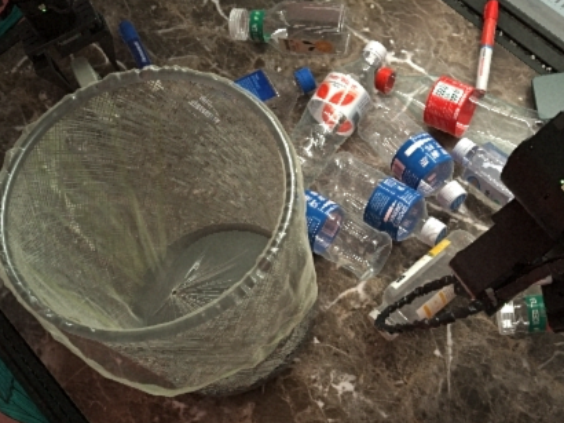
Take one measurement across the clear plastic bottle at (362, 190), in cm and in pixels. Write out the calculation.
Actual size ≈ 13.9 cm
Edge pixels: (323, 168), (423, 225)
Apparent size = sqrt((423 - 323)^2 + (225 - 168)^2) = 115 px
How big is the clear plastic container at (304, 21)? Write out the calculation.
Actual size ≈ 15.2 cm
Edge pixels: (239, 24), (352, 31)
Apparent size = sqrt((352 - 239)^2 + (31 - 24)^2) = 113 px
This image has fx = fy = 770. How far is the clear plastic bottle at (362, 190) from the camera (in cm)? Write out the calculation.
Depth = focal length * actual size / apparent size = 770 * 13.9 / 115 = 93.1 cm
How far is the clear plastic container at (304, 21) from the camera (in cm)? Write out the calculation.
Depth = focal length * actual size / apparent size = 770 * 15.2 / 113 = 103.6 cm
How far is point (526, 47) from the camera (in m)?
1.026
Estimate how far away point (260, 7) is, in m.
1.096
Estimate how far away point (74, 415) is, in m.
0.919
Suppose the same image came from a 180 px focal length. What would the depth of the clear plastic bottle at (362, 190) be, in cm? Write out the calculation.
Depth = focal length * actual size / apparent size = 180 * 13.9 / 115 = 21.8 cm
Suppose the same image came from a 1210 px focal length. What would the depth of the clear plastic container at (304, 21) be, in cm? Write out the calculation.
Depth = focal length * actual size / apparent size = 1210 * 15.2 / 113 = 162.8 cm
